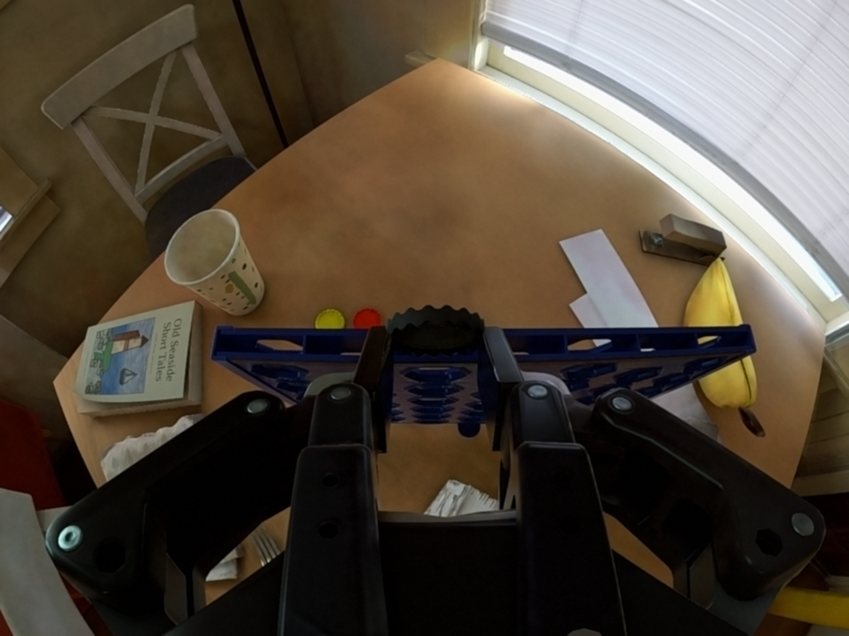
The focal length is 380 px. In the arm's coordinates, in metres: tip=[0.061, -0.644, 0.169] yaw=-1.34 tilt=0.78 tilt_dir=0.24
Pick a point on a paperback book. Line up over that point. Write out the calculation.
Paperback book: at (164, 351)
Going straight down, the gripper lands at: (429, 432)
Gap right in the picture ≈ -0.303 m
Gap up in the picture ≈ 0.067 m
Picture right, in the arm's axes = (cos(yaw), sin(yaw)) = (cos(-1.34), sin(-1.34)) = (0.229, -0.973)
Picture up, in the arm's axes = (-sin(yaw), cos(yaw)) = (0.973, 0.229)
Move = gap right × picture right + gap up × picture up = -0.303 × (0.229, -0.973) + 0.067 × (0.973, 0.229) = (-0.004, 0.310) m
Goal = tip + move = (0.061, -0.644) + (-0.004, 0.310) = (0.057, -0.334) m
Distance to move = √((-0.004)² + 0.310²) = 0.310 m
Already lined up (within 0.02 m)? 0.310 ≥ 0.02, so no
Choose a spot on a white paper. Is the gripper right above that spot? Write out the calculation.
White paper: at (614, 287)
Going straight down, the gripper lands at: (429, 432)
Gap right in the picture ≈ 0.227 m
Gap up in the picture ≈ 0.162 m
Picture right, in the arm's axes = (cos(yaw), sin(yaw)) = (cos(-1.34), sin(-1.34)) = (0.229, -0.973)
Picture up, in the arm's axes = (-sin(yaw), cos(yaw)) = (0.973, 0.229)
Move = gap right × picture right + gap up × picture up = 0.227 × (0.229, -0.973) + 0.162 × (0.973, 0.229) = (0.210, -0.184) m
Goal = tip + move = (0.061, -0.644) + (0.210, -0.184) = (0.271, -0.828) m
Distance to move = √(0.210² + (-0.184)²) = 0.279 m
Lined up (within 0.02 m)? 0.279 ≥ 0.02, so no
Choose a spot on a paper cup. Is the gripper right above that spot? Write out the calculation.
Paper cup: at (199, 248)
Going straight down, the gripper lands at: (429, 432)
Gap right in the picture ≈ -0.256 m
Gap up in the picture ≈ 0.175 m
Picture right, in the arm's axes = (cos(yaw), sin(yaw)) = (cos(-1.34), sin(-1.34)) = (0.229, -0.973)
Picture up, in the arm's axes = (-sin(yaw), cos(yaw)) = (0.973, 0.229)
Move = gap right × picture right + gap up × picture up = -0.256 × (0.229, -0.973) + 0.175 × (0.973, 0.229) = (0.112, 0.289) m
Goal = tip + move = (0.061, -0.644) + (0.112, 0.289) = (0.173, -0.355) m
Distance to move = √(0.112² + 0.289²) = 0.310 m
Lined up (within 0.02 m)? 0.310 ≥ 0.02, so no
